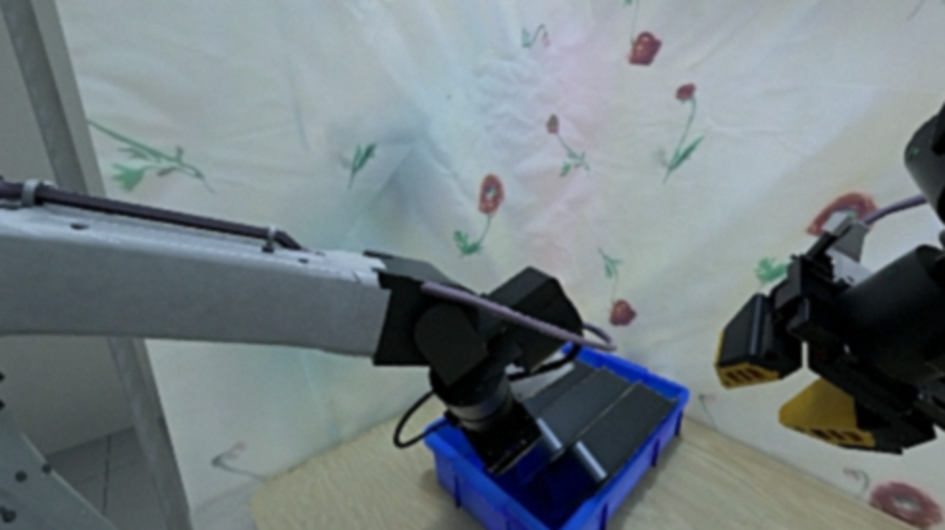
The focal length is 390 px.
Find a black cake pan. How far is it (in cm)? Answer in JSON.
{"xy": [585, 467], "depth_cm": 45.9}
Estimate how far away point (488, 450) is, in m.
0.365
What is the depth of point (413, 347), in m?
0.244
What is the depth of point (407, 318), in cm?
23.8
